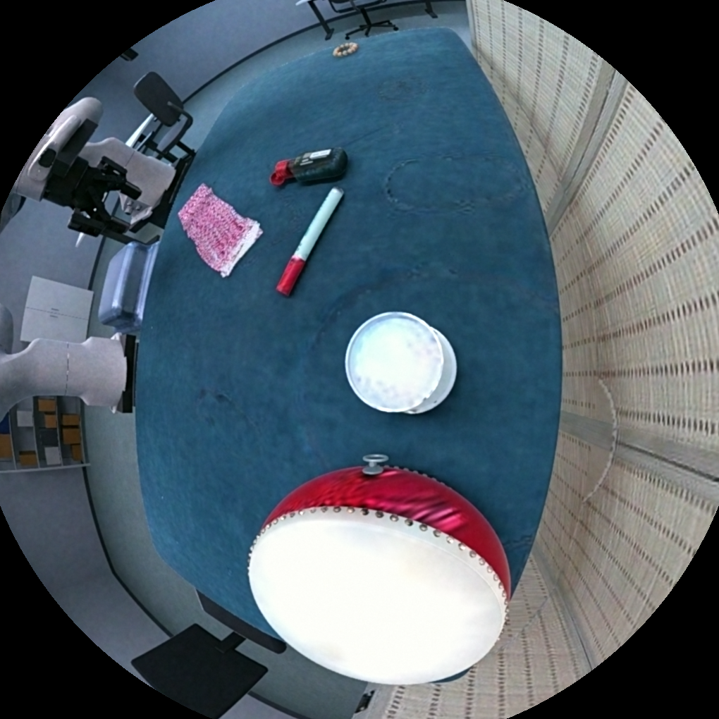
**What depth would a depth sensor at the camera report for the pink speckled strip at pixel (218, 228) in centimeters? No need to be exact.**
37cm.

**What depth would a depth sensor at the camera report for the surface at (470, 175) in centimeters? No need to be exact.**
24cm.

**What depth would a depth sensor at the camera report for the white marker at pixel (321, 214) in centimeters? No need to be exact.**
28cm.

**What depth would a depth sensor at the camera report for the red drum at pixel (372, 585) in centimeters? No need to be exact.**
13cm.

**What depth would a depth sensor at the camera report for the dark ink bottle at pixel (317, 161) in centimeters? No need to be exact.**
27cm.

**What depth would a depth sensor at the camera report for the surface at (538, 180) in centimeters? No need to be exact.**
46cm.

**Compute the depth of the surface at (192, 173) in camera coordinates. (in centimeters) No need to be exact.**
45cm.

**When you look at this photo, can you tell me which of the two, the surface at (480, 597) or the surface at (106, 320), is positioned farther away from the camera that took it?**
The surface at (106, 320).

